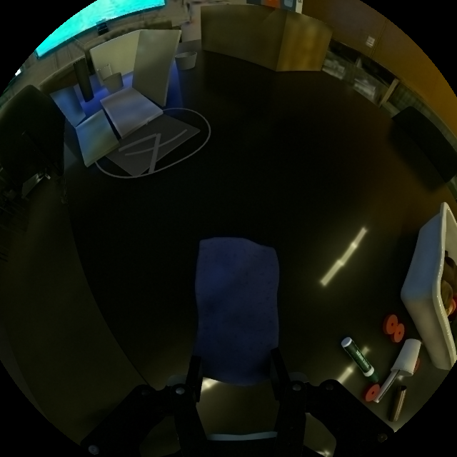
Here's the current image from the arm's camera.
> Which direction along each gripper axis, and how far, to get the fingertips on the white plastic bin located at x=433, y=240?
right by 0.396 meters, then up by 0.069 meters, then forward by 0.078 meters
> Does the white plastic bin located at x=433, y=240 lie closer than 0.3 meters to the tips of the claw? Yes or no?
no
